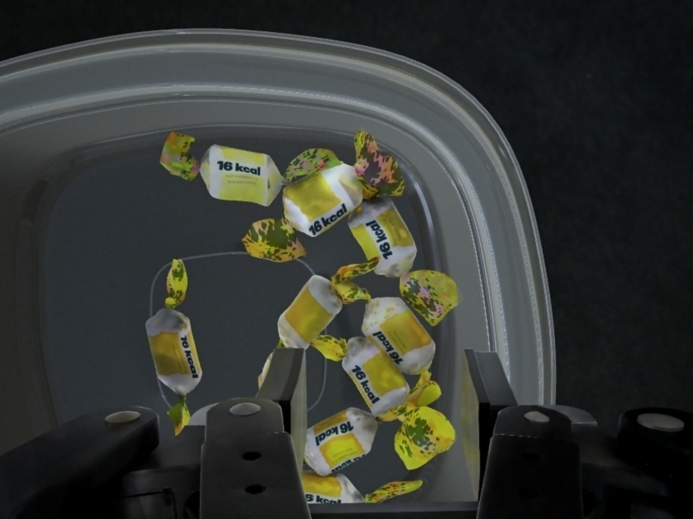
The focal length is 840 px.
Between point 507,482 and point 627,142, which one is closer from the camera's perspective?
point 507,482

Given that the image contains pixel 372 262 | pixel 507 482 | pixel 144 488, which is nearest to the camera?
pixel 507 482

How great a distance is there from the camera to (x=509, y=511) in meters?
0.094

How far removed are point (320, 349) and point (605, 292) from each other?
9.1cm

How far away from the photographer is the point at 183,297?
259mm

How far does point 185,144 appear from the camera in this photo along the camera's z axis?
0.247 meters

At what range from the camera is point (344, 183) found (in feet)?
0.803

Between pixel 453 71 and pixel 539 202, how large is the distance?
0.157 feet

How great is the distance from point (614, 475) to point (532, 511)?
39 millimetres

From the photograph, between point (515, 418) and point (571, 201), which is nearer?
point (515, 418)

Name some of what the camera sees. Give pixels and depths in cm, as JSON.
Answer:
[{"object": "yellow sweet", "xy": [179, 342], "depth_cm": 25.6}]

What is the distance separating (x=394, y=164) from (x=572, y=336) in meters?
0.080

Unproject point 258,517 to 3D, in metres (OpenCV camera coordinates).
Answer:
(-0.010, 0.028, 0.092)

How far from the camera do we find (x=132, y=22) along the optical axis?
0.254 m

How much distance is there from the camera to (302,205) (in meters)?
0.246

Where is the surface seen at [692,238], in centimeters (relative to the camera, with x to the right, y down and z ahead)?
(10.7, -0.7, 25.7)

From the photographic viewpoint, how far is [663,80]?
0.249 m

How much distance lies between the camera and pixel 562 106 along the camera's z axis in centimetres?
25.2
